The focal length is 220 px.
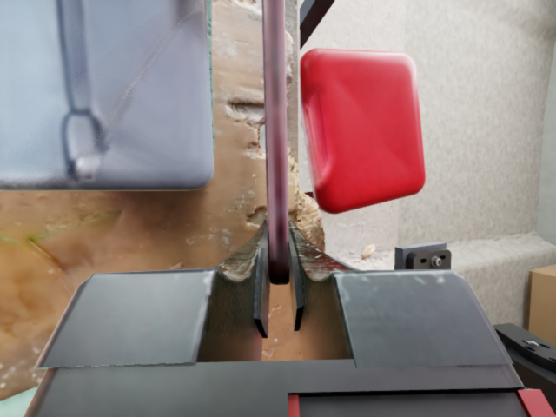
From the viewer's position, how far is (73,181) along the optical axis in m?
0.071

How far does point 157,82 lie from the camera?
0.251 ft

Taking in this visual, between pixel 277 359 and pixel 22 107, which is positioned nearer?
pixel 22 107

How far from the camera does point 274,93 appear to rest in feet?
0.330

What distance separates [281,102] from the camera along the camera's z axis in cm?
10.1

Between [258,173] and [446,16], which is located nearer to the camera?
[258,173]

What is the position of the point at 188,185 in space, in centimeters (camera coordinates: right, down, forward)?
(-3.5, -0.9, 8.4)

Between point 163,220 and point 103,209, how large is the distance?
4.1 cm

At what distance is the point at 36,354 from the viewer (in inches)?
6.04

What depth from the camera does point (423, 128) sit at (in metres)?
1.251

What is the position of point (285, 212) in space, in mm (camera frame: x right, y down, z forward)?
(4, 2, 105)

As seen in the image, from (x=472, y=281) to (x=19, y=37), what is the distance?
1810mm

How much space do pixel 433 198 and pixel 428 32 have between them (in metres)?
0.931

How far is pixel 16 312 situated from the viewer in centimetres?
14.8

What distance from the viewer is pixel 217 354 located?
3.4 cm

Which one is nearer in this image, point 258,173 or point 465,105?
point 258,173

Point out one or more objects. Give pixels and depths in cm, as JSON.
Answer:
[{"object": "phone", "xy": [276, 221], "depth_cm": 10.6}]

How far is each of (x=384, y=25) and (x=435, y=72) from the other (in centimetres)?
42.8
